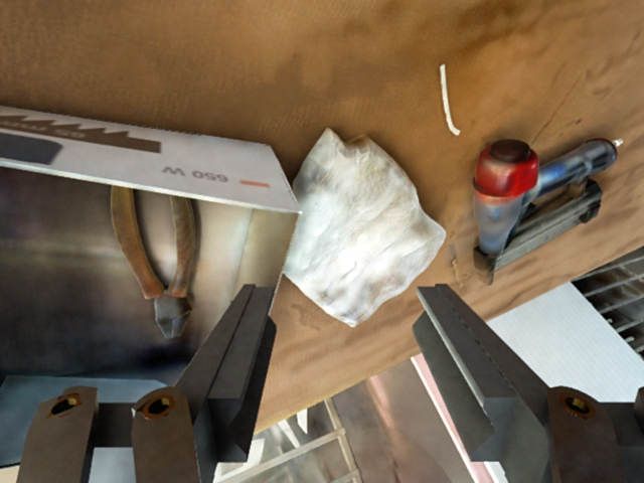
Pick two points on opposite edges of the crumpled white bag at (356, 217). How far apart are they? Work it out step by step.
Real span ≈ 15.9 cm
Opposite edges: (292, 282), (403, 171)
Span in the image = √((403 - 292)² + (282 - 171)²) = 157 px
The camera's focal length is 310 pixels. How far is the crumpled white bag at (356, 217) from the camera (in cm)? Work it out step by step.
Distance = focal length × real span / span in the image = 310 × 15.9 / 157 = 31.4 cm
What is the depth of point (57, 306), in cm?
26.1
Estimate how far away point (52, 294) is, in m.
0.253
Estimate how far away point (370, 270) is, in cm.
34.6
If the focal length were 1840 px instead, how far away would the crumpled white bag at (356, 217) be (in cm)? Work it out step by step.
Distance = focal length × real span / span in the image = 1840 × 15.9 / 157 = 186.3 cm
